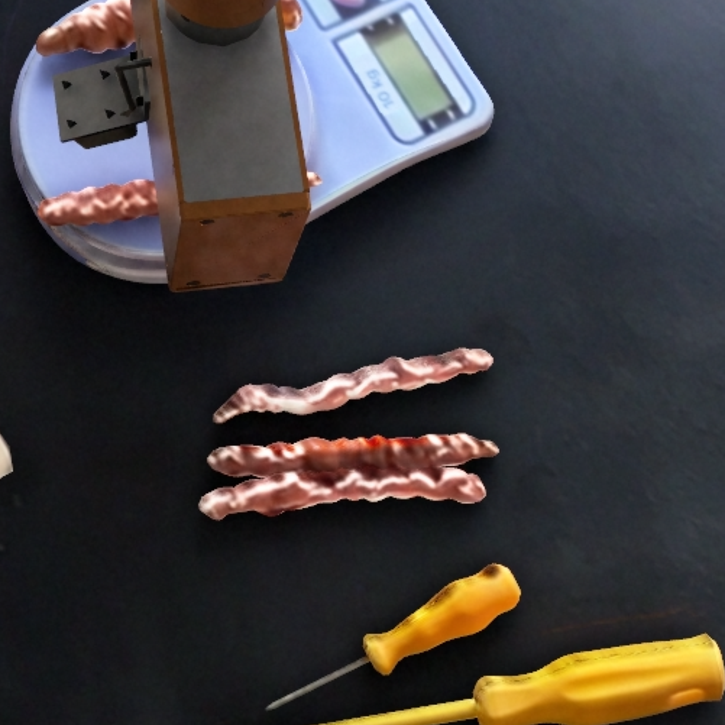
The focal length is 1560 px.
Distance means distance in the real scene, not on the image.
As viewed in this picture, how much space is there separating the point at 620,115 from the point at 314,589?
0.910ft

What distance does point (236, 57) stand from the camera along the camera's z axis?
0.527m

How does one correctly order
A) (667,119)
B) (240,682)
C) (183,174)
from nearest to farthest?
(183,174)
(240,682)
(667,119)

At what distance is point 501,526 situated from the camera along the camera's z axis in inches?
28.80

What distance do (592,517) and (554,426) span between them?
0.046 m

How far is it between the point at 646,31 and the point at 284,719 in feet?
1.251

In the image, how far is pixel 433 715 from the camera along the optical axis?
0.695 metres

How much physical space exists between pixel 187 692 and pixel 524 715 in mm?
154

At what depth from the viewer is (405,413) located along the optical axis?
2.435ft

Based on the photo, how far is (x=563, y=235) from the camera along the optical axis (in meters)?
0.764

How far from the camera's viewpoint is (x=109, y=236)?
715 mm

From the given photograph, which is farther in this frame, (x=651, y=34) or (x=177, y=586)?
(x=651, y=34)

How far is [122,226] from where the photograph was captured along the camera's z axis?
716 millimetres

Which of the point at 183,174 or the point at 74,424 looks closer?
the point at 183,174

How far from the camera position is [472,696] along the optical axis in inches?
28.10

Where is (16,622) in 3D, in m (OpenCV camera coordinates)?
(-0.160, 0.120, 0.715)

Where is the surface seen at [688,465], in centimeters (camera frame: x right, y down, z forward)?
(15.4, 4.9, 74.1)
